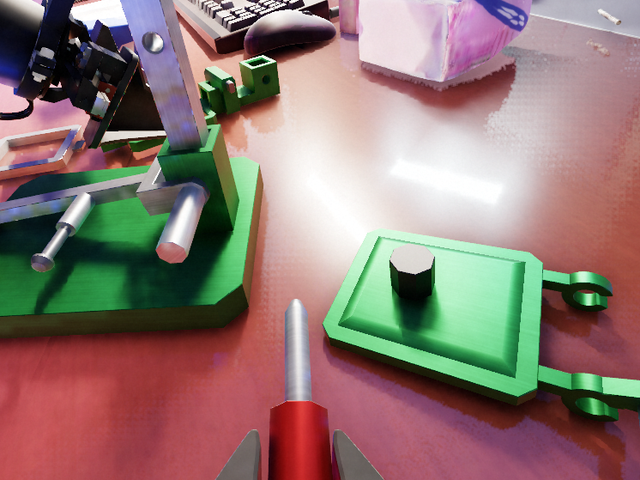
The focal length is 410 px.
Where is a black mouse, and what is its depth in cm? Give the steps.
Pixel: (301, 31)
Opposite edges: (244, 37), (328, 20)
Size in pixels = √((328 - 244)² + (37 - 20)²) = 86 px
Physical size ≈ 9.7 cm
Distance from the camera = focal length × physical size / size in pixels = 410 × 9.7 / 86 = 46.2 cm
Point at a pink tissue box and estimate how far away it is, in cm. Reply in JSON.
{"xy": [459, 1], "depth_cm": 30.0}
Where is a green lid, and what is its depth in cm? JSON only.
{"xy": [473, 342], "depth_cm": 14.0}
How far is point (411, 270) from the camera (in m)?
0.152
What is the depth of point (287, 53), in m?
0.439
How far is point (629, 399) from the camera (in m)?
0.116
